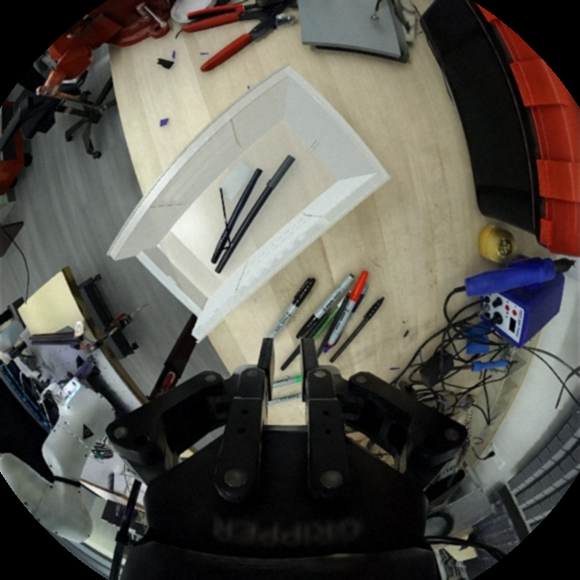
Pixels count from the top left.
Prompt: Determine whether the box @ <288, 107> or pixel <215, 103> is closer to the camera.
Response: box @ <288, 107>

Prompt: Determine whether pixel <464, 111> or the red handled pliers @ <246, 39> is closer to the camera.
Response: red handled pliers @ <246, 39>

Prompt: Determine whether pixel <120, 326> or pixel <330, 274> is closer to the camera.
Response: pixel <330, 274>

